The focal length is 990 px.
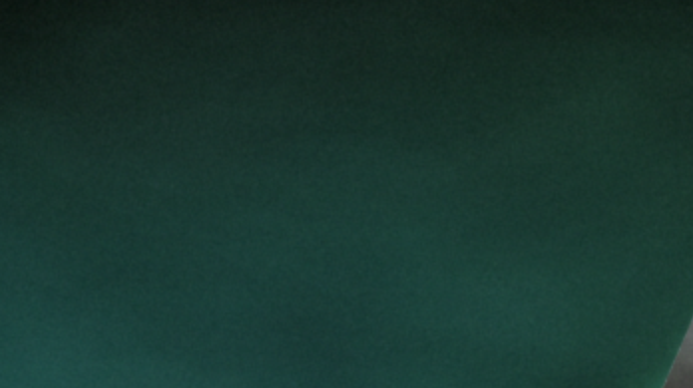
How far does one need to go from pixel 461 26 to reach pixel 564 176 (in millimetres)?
14

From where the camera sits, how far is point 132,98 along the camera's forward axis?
0.210ft

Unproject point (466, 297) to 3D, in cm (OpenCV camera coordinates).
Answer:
(0.9, 0.8, 7.5)

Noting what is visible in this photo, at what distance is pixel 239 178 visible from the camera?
0.068 metres

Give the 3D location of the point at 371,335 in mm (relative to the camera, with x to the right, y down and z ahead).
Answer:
(2, 11, 77)

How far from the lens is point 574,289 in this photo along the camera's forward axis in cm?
7.5

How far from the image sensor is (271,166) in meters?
0.068

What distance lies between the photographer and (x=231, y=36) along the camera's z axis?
0.062 meters

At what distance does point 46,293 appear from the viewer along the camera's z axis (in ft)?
0.242

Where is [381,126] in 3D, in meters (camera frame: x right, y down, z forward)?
(0.002, -0.004, 0.066)

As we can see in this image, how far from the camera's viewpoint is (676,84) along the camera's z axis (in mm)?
65

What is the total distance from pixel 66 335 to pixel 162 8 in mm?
30

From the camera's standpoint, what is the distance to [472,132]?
0.219 feet

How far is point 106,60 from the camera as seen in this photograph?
62 millimetres
